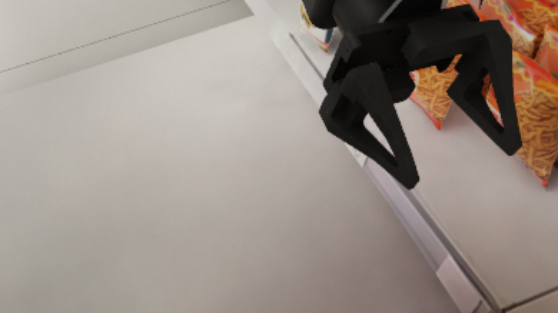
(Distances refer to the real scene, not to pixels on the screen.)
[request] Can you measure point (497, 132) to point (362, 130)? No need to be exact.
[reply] Roughly 0.1 m.
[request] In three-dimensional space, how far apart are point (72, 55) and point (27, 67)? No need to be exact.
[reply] Roughly 0.1 m.
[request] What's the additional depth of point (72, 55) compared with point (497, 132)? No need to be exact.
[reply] Roughly 1.2 m.
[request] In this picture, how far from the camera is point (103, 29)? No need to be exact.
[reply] Roughly 1.7 m.
